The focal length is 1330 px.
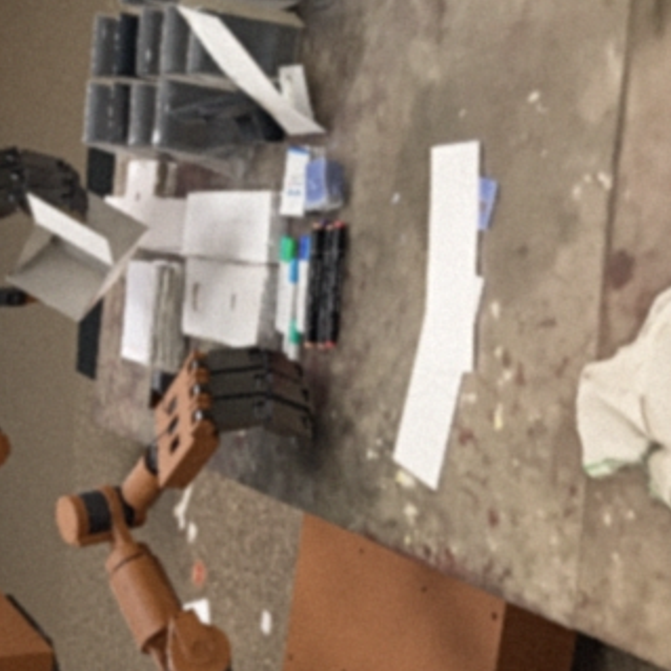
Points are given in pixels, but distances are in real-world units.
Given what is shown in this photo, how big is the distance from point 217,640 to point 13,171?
688 millimetres

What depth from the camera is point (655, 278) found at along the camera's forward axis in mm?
1234

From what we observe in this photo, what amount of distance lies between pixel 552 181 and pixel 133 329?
35.01 inches

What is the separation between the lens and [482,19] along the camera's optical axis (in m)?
1.460

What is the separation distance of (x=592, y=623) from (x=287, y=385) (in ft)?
1.717

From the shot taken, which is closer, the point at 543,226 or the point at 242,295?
the point at 543,226

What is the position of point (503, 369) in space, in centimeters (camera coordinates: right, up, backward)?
(17.9, -3.6, -141.3)

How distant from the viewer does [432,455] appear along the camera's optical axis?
4.945 feet

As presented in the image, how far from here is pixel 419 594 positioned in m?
2.163

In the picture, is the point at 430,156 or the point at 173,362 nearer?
the point at 430,156

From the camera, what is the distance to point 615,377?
1252mm

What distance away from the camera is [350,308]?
1662mm

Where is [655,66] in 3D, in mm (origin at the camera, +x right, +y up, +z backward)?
(301, 253, -1241)

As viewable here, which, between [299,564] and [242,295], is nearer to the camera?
[242,295]

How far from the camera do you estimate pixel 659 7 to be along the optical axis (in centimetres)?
123.9

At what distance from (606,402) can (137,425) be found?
1.089 m

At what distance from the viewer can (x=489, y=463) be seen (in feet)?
4.685
